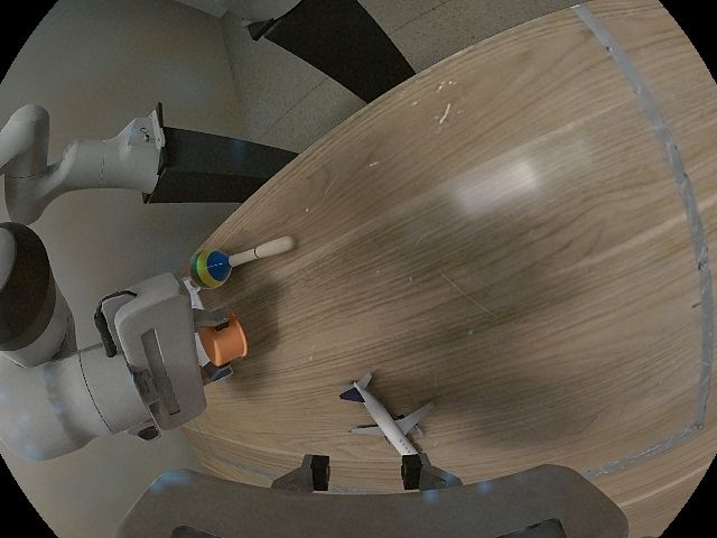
Input: How far across, left or right, is the maraca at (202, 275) from the jaws? Use cm. Round it. Reply in plain English.
Output: It comes to 22 centimetres to the left.
Input: How far does the arm still need to advance before the fingertips are even with the maraca? Use cm. Round it. Reply in plain English.
Output: 19 centimetres ahead.
Input: displacement to the orange cup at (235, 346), fingertip origin, gripper axes
Use cm. Round it. Reply in plain English.
Output: Should be 14 centimetres to the left, 4 centimetres up and 13 centimetres forward.
Input: How far left or right should I steer the arm to line up with pixel (270, 434)? Use cm. Round it. Reply in plain English.
Output: Roughly 16 centimetres to the left.
